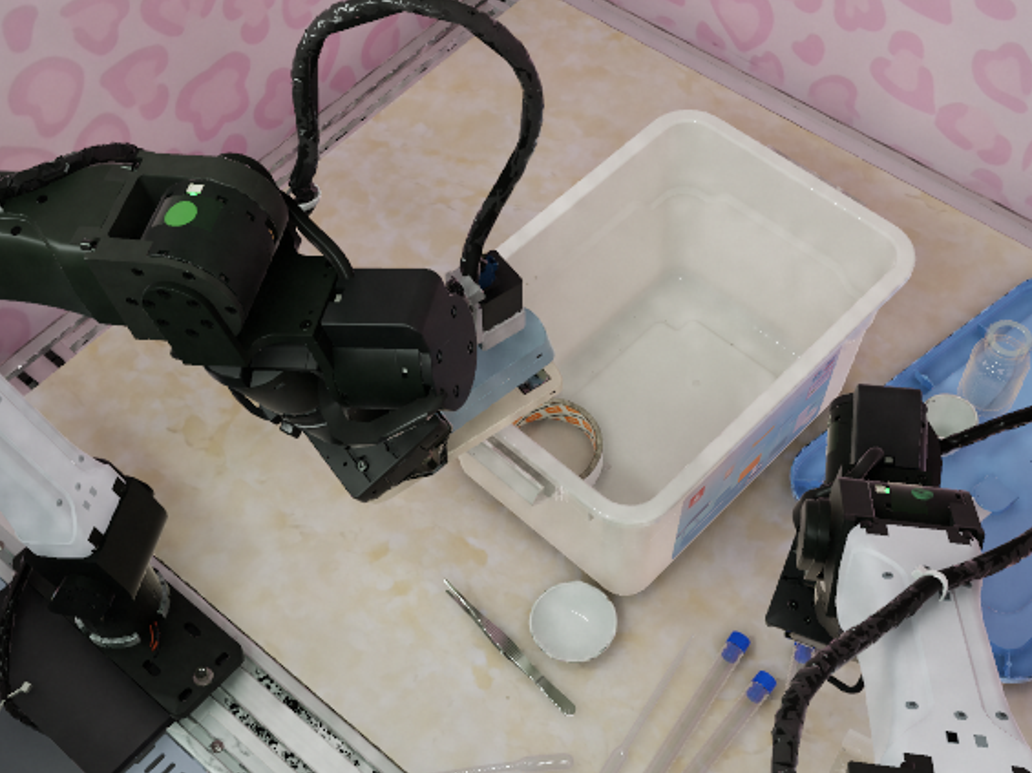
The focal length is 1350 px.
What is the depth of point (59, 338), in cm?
123.9
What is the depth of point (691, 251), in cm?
115.9
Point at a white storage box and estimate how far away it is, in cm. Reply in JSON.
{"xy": [676, 315], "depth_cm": 116.7}
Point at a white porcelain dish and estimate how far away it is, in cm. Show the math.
Pixel: (570, 629)
Opposite edges: (530, 622), (617, 622)
Size in pixels = 617 − 530 = 87 px
Real size ≈ 6.4 cm
Distance from the camera = focal length × real size / size in pixels = 1350 × 6.4 / 87 = 99.3 cm
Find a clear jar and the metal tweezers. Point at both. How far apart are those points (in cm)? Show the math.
Clear jar: pixel (990, 381), depth ≈ 104.8 cm
Metal tweezers: pixel (481, 622), depth ≈ 100.2 cm
Offset across the image ≈ 43.5 cm
Depth offset = 104.8 − 100.2 = 4.6 cm
Distance = √(offset across the image² + depth offset²) = √(43.5² + 4.6²) = 43.7 cm
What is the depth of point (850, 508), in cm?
65.8
